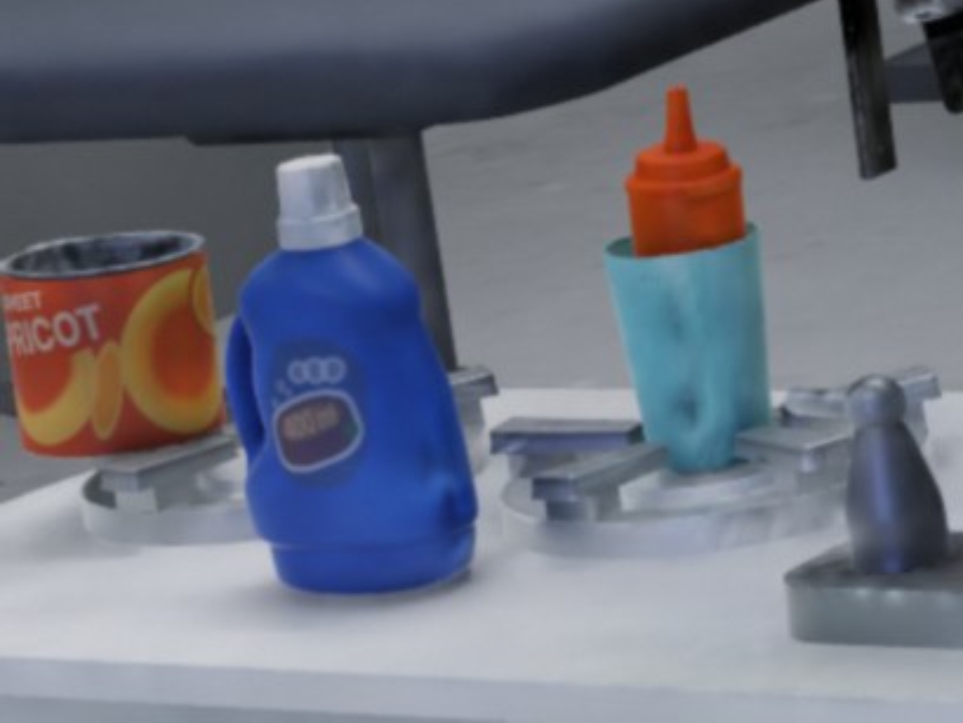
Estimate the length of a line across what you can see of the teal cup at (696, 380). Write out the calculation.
Physical span ≈ 6.8 cm
Edge pixels: (682, 254), (707, 470)
Span in pixels = √((707 − 682)² + (470 − 254)²) = 217 px
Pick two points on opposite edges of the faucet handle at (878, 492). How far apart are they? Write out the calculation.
Physical span ≈ 5.3 cm
Edge pixels: (842, 391), (908, 572)
Span in pixels = √((908 − 842)² + (572 − 391)²) = 193 px
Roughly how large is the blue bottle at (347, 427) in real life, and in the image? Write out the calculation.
Physical span ≈ 10.2 cm
Edge pixels: (312, 250), (380, 593)
Span in pixels = √((380 − 312)² + (593 − 250)²) = 350 px
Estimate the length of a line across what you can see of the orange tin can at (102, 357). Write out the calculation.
Physical span ≈ 6.5 cm
Edge pixels: (11, 370), (216, 342)
Span in pixels = √((216 − 11)² + (370 − 342)²) = 207 px
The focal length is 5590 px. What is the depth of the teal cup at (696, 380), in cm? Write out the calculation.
Distance from the camera = focal length × physical span / span in pixels = 5590 × 6.8 / 217 = 175.2 cm
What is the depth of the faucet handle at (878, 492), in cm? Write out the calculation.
Distance from the camera = focal length × physical span / span in pixels = 5590 × 5.3 / 193 = 153.5 cm
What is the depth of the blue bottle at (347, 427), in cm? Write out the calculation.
Distance from the camera = focal length × physical span / span in pixels = 5590 × 10.2 / 350 = 162.9 cm
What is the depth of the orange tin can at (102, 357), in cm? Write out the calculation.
Distance from the camera = focal length × physical span / span in pixels = 5590 × 6.5 / 207 = 175.5 cm
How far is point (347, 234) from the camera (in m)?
1.63
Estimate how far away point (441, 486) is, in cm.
163.0
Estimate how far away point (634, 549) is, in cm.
163.8
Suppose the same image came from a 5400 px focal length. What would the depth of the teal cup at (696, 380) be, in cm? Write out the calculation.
Distance from the camera = focal length × physical span / span in pixels = 5400 × 6.8 / 217 = 169.2 cm
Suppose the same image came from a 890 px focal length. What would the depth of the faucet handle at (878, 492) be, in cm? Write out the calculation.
Distance from the camera = focal length × physical span / span in pixels = 890 × 5.3 / 193 = 24.4 cm
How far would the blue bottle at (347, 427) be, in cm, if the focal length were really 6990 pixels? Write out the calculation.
Distance from the camera = focal length × physical span / span in pixels = 6990 × 10.2 / 350 = 203.7 cm
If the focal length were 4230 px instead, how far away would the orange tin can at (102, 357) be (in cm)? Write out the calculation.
Distance from the camera = focal length × physical span / span in pixels = 4230 × 6.5 / 207 = 132.8 cm
